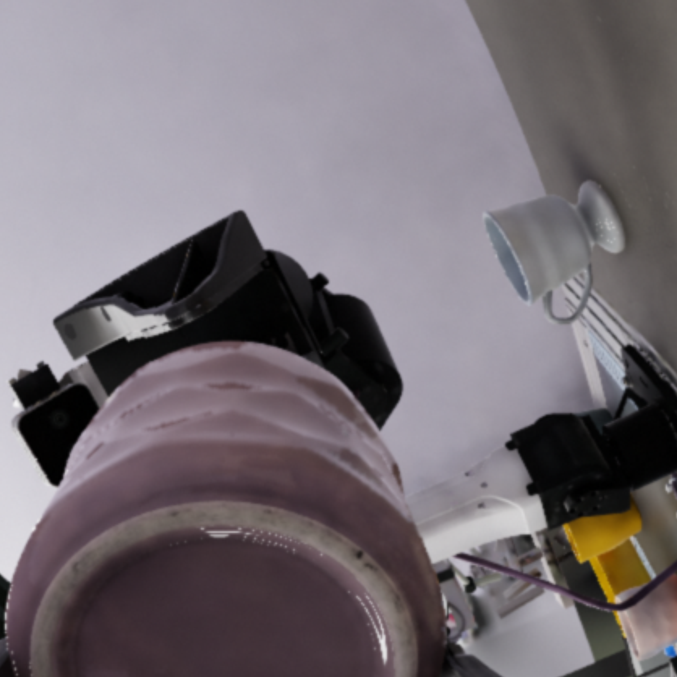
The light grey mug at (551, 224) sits 536 mm from the camera.
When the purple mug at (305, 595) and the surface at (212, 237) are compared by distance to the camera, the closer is the purple mug at (305, 595).
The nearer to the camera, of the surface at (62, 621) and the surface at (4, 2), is the surface at (62, 621).
